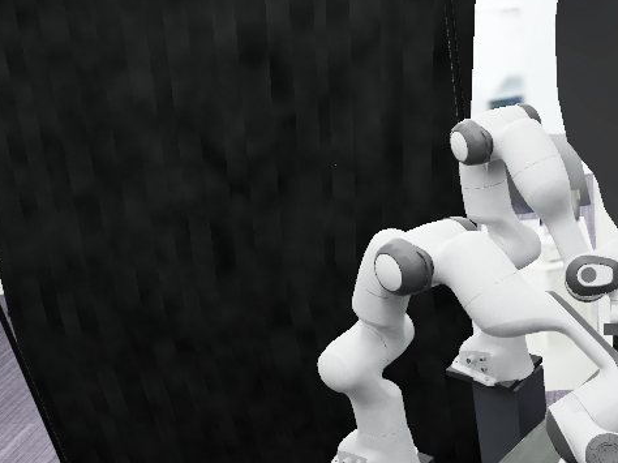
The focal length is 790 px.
Length of the straight line joining the spot at [65, 162] and the spot at [370, 151]? (in m) Number only.
0.90
Let me know the depth of the spot at [191, 39]. (in m) Number only.
2.29
What's the distance between the spot at [393, 162] and the spot at [191, 39]? (in m) Number only.
0.67
Can you tell if the spot at [65, 162] is closer to the camera than the spot at [531, 257]? Answer yes or no.
No.
